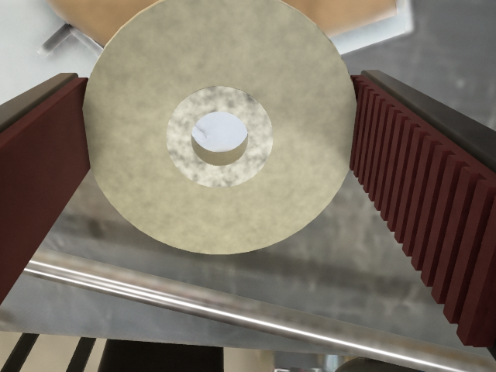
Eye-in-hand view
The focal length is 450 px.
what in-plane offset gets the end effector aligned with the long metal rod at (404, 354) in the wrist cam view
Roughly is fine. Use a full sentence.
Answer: The sideways and vertical offset from the gripper's axis to the long metal rod is 9 cm to the right and 14 cm down.
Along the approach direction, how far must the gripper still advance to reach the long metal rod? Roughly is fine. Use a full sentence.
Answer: The gripper's remaining advance to be level with the long metal rod is 5 cm.
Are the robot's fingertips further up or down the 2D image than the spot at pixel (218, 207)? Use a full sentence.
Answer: In the 2D image, the robot's fingertips appear further up.
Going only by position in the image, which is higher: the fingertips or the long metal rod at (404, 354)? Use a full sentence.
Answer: In the image, the fingertips appear higher than the long metal rod at (404, 354).
